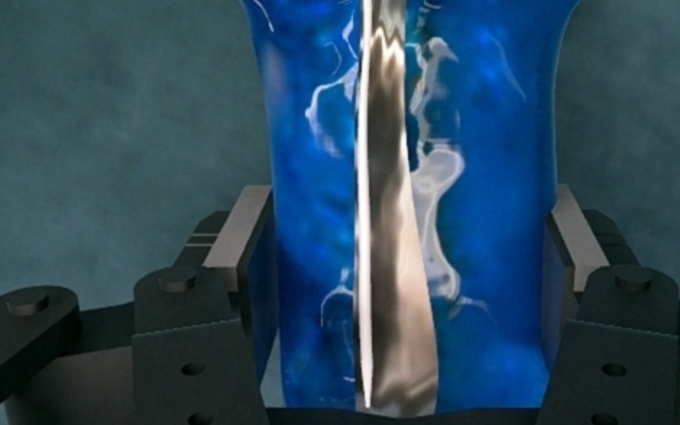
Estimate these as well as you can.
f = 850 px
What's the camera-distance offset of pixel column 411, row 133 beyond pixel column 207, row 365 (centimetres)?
~3.7 centimetres

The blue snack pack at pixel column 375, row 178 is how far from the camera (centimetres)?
~12.6 centimetres

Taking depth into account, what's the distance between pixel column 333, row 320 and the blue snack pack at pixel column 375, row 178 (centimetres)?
~2.4 centimetres

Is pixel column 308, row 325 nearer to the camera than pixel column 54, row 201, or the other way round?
Pixel column 308, row 325

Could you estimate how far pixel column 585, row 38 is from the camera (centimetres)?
~17.6 centimetres

